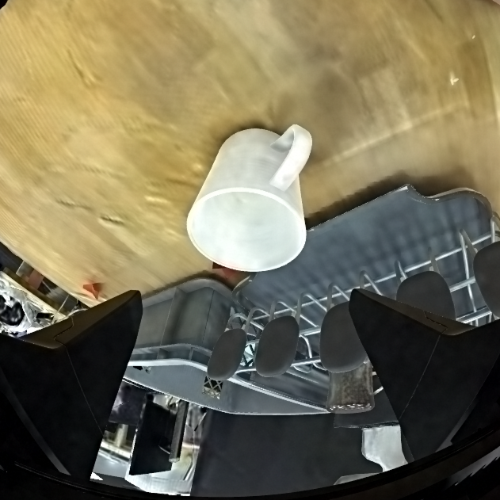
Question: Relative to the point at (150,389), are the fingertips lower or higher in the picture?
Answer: Higher

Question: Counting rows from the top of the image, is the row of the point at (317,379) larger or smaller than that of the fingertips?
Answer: Larger

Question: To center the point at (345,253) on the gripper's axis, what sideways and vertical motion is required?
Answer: 4.2 in to the right, 1.2 in down

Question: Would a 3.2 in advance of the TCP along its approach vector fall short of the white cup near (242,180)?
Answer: No

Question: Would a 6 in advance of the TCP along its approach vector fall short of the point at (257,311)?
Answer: Yes

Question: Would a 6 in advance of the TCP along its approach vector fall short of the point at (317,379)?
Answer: Yes

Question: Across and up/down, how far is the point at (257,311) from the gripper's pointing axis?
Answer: 1.3 in to the right, 5.4 in down

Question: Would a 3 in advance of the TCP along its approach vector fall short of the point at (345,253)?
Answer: Yes

